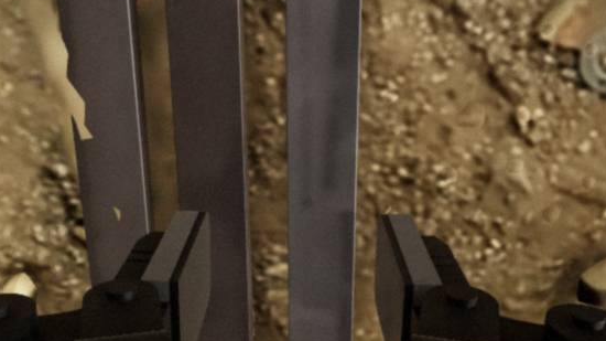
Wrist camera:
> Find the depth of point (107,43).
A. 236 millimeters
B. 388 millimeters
A
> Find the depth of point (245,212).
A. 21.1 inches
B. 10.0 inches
B
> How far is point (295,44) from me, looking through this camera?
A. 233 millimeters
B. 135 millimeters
A
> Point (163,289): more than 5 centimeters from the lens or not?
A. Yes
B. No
A
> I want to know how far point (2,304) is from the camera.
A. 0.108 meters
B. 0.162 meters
A
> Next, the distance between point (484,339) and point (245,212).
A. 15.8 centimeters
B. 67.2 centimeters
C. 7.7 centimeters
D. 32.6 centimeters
A
